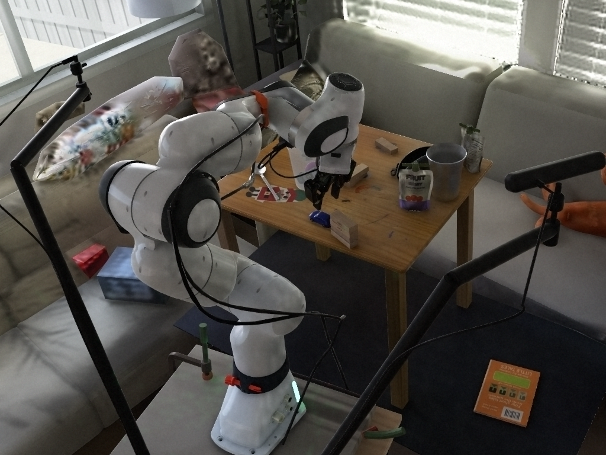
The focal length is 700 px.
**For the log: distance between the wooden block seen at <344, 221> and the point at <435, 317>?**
0.59 meters

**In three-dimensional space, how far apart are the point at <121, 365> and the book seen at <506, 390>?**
1.17 meters

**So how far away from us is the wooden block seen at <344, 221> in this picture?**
1.61 meters

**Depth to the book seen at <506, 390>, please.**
1.92 meters

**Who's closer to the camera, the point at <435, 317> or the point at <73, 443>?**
The point at <435, 317>

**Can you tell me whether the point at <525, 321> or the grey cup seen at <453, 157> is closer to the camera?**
The grey cup seen at <453, 157>

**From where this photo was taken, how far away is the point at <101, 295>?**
2.48 meters

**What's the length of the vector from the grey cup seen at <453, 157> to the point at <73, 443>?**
1.41 meters

